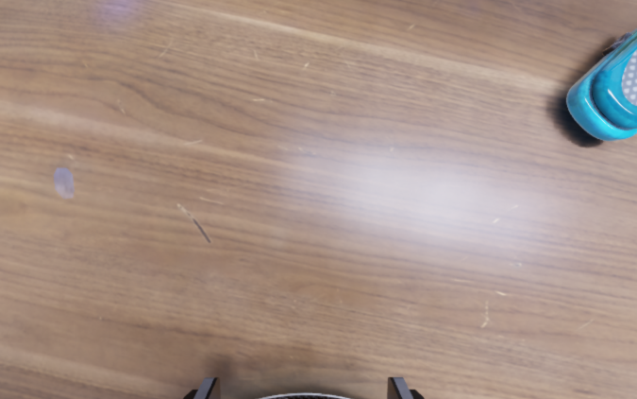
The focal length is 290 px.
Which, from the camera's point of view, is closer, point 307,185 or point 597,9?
point 307,185

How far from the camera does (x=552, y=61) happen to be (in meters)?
0.235

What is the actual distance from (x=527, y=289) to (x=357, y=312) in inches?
4.97

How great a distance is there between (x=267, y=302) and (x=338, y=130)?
13.9 cm

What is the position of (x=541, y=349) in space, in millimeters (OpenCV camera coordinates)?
(161, 109, 213)

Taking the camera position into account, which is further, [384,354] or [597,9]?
[597,9]

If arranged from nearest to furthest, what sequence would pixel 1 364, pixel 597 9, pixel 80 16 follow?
pixel 1 364 < pixel 80 16 < pixel 597 9

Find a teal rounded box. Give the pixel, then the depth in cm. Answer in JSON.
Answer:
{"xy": [634, 61], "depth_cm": 20.3}

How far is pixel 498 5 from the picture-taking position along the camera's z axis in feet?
0.778

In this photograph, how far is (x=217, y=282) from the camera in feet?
0.675

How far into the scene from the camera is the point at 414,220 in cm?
21.7

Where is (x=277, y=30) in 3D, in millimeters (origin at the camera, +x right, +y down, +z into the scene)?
(-33, -133, 227)

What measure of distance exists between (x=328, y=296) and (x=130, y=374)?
0.502 feet

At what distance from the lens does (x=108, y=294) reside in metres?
0.201

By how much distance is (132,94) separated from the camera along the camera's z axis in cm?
21.6

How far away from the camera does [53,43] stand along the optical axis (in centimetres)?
21.7

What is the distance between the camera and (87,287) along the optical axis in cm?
20.1

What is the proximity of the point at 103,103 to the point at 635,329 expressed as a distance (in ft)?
1.415
